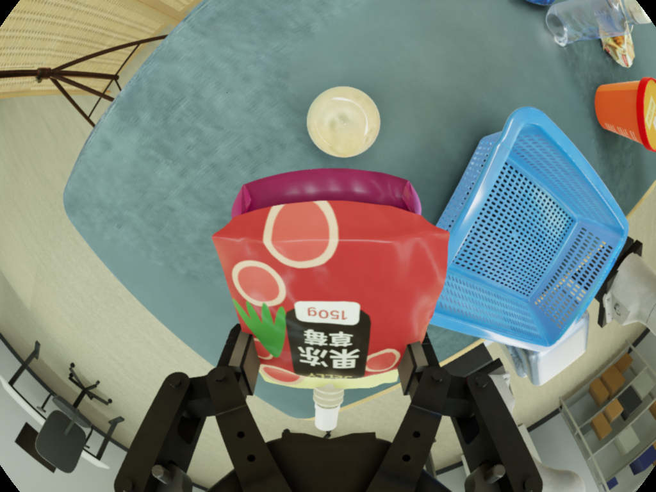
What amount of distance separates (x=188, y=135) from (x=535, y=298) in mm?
633

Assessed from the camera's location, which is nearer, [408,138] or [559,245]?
[408,138]

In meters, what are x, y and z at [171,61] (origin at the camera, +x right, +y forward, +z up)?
(-0.203, 0.254, 0.240)

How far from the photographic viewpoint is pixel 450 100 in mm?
283

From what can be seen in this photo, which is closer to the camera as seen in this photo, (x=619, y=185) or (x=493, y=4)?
(x=493, y=4)

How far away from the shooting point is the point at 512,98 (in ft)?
0.898

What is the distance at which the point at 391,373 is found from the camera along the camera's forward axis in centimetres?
14.0

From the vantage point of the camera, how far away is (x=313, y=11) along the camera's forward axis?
0.237m

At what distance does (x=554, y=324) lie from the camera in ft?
1.152

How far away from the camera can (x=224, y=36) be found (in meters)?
0.246

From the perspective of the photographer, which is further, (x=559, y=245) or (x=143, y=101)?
(x=559, y=245)

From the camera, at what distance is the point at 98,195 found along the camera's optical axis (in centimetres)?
32.8

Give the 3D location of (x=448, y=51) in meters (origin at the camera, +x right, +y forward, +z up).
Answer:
(0.150, 0.254, 0.242)

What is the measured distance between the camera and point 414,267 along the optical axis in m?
0.093

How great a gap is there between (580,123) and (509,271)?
288 millimetres

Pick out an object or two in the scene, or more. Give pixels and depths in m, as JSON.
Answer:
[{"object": "blue basket", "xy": [589, 191], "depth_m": 0.242}, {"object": "jar", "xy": [338, 129], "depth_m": 0.218}, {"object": "red pouch", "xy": [302, 262], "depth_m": 0.089}]

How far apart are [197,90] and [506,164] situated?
1.397 ft

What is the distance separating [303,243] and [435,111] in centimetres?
29.8
